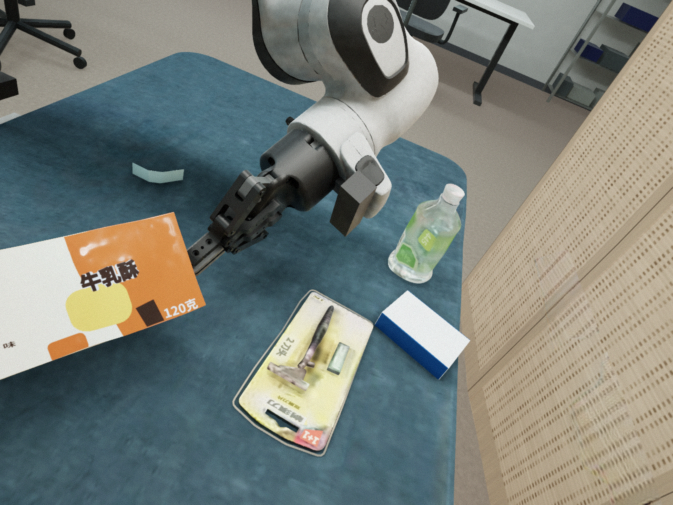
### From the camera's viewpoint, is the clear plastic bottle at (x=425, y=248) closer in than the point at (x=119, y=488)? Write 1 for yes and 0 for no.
0

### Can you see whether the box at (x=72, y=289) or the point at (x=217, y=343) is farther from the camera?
the point at (x=217, y=343)

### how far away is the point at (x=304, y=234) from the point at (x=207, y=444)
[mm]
~331 mm

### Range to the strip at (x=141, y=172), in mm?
~615 mm

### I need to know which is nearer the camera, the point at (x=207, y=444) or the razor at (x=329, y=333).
the point at (x=207, y=444)

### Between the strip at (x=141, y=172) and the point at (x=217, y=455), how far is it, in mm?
~410 mm

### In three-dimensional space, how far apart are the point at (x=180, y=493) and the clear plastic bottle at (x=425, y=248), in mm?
~399 mm

